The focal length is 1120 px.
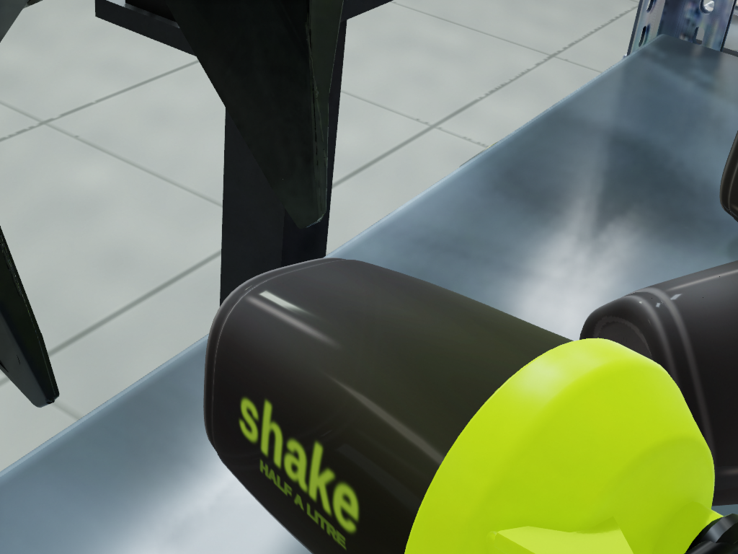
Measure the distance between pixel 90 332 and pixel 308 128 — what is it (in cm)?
155.4

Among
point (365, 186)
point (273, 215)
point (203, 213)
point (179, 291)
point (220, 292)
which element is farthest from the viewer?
point (365, 186)

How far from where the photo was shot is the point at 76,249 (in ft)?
6.489

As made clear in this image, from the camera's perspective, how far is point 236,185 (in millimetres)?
740

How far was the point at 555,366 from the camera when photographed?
23.5 centimetres

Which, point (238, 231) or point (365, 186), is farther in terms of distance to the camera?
point (365, 186)

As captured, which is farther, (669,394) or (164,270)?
(164,270)

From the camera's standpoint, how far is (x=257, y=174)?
0.724 meters

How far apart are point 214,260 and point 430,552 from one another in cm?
179.1

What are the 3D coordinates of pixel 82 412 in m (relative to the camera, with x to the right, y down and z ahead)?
(-0.415, 0.196, 1.626)

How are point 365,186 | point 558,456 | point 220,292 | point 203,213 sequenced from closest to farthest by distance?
point 558,456
point 220,292
point 203,213
point 365,186

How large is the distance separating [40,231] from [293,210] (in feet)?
5.867

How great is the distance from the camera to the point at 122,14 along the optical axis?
609mm

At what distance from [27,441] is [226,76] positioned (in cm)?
135.8

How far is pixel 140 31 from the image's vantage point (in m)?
0.606

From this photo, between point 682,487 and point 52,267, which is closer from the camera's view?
point 682,487

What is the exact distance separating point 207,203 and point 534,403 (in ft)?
6.441

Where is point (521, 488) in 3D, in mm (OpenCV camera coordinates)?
(30, 42, 220)

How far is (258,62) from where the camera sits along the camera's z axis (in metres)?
0.297

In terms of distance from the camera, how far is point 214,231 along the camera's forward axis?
2073 millimetres

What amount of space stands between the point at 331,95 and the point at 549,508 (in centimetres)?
52.6

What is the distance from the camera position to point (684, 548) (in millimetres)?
239

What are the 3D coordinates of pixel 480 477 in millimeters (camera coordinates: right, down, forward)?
(22, 40, 222)
